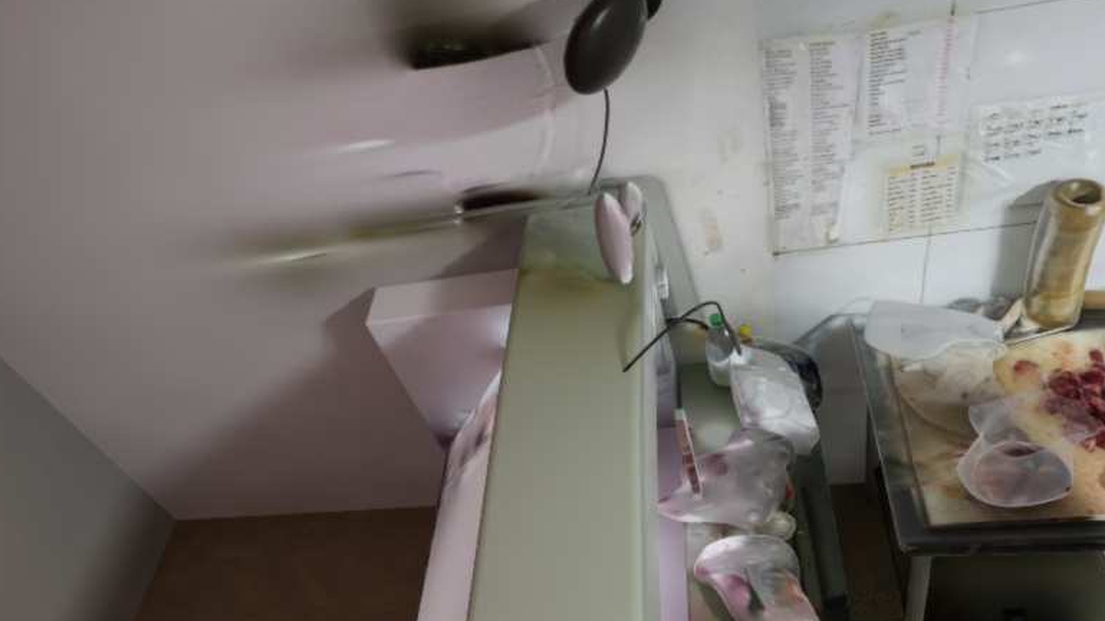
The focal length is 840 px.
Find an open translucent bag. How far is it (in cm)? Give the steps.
Pixel: (1023, 443)
Endpoints: (1016, 505), (1040, 389)
Apparent size = √((1040 − 1016)² + (505 − 389)²) = 118 px
Actual size ≈ 24.2 cm
Depth = focal length × actual size ÷ apparent size = 840 × 24.2 ÷ 118 = 172.3 cm
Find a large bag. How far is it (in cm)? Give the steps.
Pixel: (750, 469)
Endpoints: (723, 522), (734, 431)
Apparent size = √((734 − 723)² + (522 − 431)²) = 92 px
Actual size ≈ 22.1 cm
Depth = focal length × actual size ÷ apparent size = 840 × 22.1 ÷ 92 = 201.8 cm
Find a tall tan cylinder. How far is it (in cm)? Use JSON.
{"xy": [1049, 299], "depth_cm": 197.6}
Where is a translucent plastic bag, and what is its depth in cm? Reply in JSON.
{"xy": [936, 332], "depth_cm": 201.9}
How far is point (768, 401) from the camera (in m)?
2.055
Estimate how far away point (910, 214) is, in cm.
198.4
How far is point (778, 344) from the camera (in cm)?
221.3
